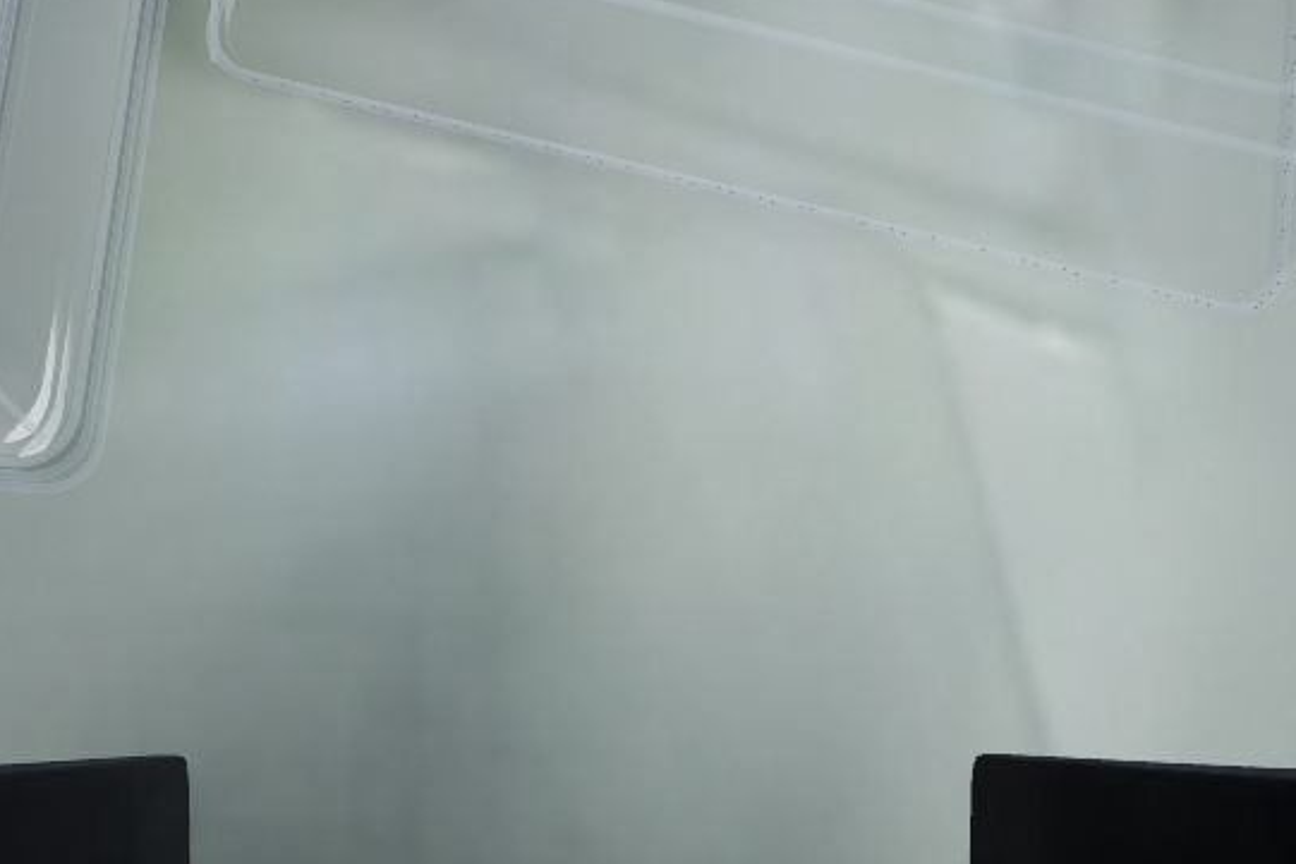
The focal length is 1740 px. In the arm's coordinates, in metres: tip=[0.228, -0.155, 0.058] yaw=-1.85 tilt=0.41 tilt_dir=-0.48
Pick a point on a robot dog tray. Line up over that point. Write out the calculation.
Robot dog tray: pixel (473, 1)
Where the gripper would land: (476, 812)
Error right in the image ≈ -0.005 m
Error up in the image ≈ 0.100 m
Image right, in the arm's axes = (cos(yaw), sin(yaw)) = (cos(-1.85), sin(-1.85)) = (-0.276, -0.961)
Image up, in the arm's axes = (-sin(yaw), cos(yaw)) = (0.961, -0.276)
Move = error right × image right + error up × image up = -0.005 × (-0.276, -0.961) + 0.100 × (0.961, -0.276) = (0.097, -0.023) m
Target = tip + move = (0.228, -0.155) + (0.097, -0.023) = (0.325, -0.178) m
Length of the move = √(0.097² + (-0.023)²) = 0.100 m
Lined up to begin with (within 0.02 m)? 0.100 ≥ 0.02, so no
